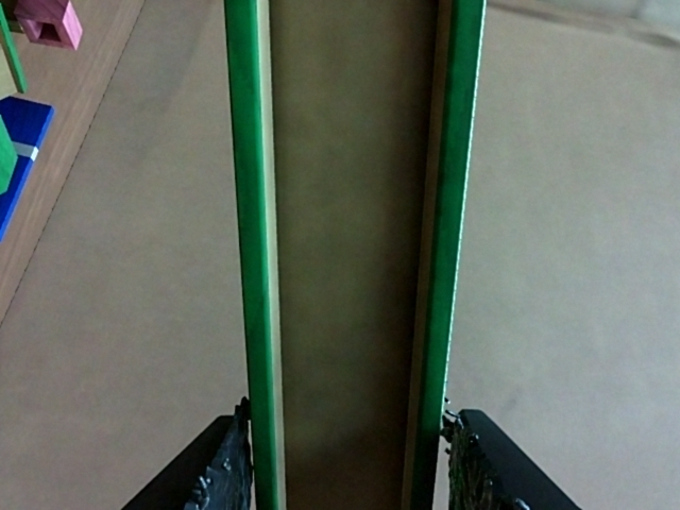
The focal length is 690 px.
What's the camera depth reading for point (x=166, y=160)? Measure in cm. A rough figure will do. Number only.
Answer:
69
How far back from the lens is point (x=134, y=329)? Measure in cm. A rough figure will do. Number only.
Answer:
58
Is point (x=3, y=410) farther from the camera than point (x=115, y=58), or is it the other way around?
Answer:
point (x=115, y=58)
How long would a straight line from point (x=3, y=410) to point (x=414, y=48) be? Measure in cm. A rough figure will do. Number only.
Answer:
54
Which sits further from the lens, point (x=414, y=48) or point (x=624, y=405)?
Answer:
point (x=624, y=405)
Please determine how far apart point (x=624, y=405) and point (x=428, y=81) are. Measure in cm. A rough figure will do. Number only.
Answer:
59
What's the depth to point (x=428, y=81)? Measure in cm. A rough figure will do. Number only.
Answer:
8
